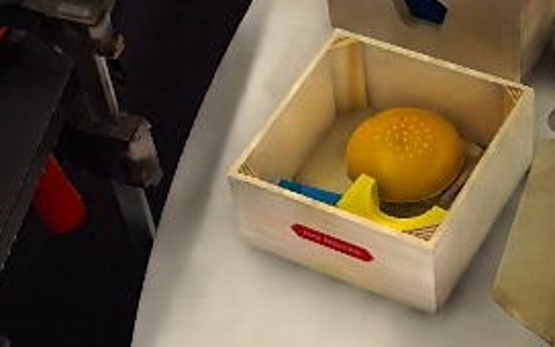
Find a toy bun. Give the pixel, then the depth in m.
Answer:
(415, 162), 0.928 m

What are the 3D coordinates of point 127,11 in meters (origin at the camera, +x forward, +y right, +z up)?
(2.215, -0.214, 0.232)

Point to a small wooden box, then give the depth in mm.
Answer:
[476, 105], 943 mm

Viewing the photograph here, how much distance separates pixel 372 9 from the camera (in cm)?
102.1

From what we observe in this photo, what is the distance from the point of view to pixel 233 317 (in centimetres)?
90.8

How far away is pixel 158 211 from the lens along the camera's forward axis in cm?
196.2

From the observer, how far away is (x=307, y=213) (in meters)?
0.883

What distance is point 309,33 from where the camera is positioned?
105.7 centimetres

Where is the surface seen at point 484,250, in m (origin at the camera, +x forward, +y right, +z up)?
(0.919, 0.121, -0.045)

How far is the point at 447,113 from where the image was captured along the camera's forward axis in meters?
0.963

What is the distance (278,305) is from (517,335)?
13.8 cm

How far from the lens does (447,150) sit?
936mm

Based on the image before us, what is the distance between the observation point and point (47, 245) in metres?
1.946
